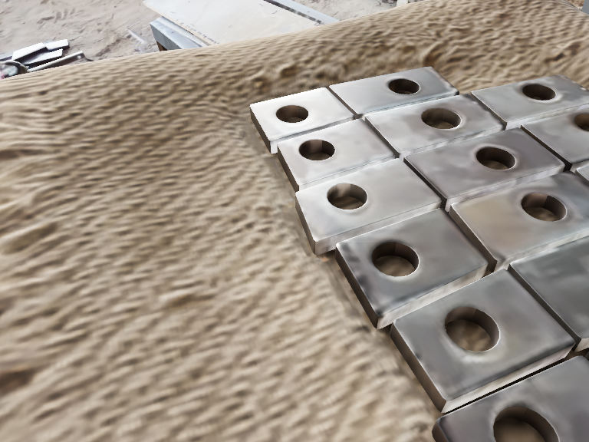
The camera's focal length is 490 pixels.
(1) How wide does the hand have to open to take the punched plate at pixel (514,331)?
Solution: About 0.023 meters, judging by the image.
